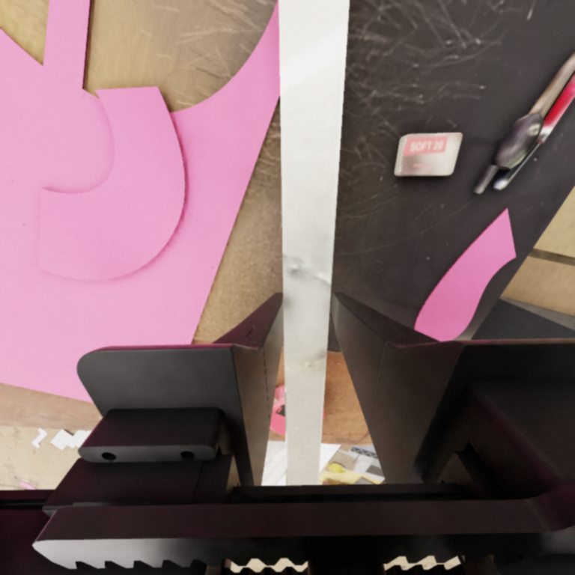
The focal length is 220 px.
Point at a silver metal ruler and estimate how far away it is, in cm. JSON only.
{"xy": [317, 46], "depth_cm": 7.7}
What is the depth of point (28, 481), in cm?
57.1
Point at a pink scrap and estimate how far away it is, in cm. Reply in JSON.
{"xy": [442, 308], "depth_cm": 17.4}
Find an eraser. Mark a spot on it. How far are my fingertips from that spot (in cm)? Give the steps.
Where the fingertips would meet: pixel (304, 302), depth ≈ 11.4 cm
Eraser: pixel (417, 162), depth ≈ 12.5 cm
Ahead = object depth − fingertip depth = 12.5 − 11.4 = 1.1 cm
Right of the fingertips ≈ 6.5 cm
Down from the fingertips ≈ -7.8 cm
Distance = √(ahead² + right² + down²) = √(1.1² + 6.5² + (-7.8)²) = 10.2 cm
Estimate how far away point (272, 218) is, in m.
0.143
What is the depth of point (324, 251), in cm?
10.3
